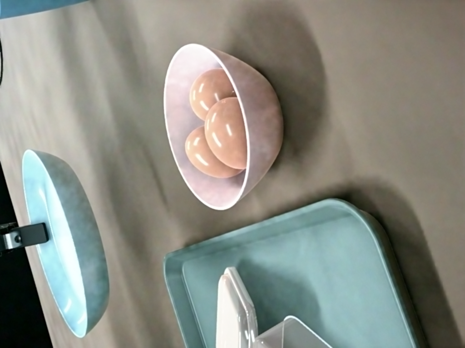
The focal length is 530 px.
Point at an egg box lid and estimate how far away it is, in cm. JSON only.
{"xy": [231, 294], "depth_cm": 42.2}
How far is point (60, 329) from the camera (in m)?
1.397
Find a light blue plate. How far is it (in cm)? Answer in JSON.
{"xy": [78, 305], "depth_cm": 55.0}
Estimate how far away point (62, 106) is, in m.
0.870
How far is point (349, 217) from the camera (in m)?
0.332
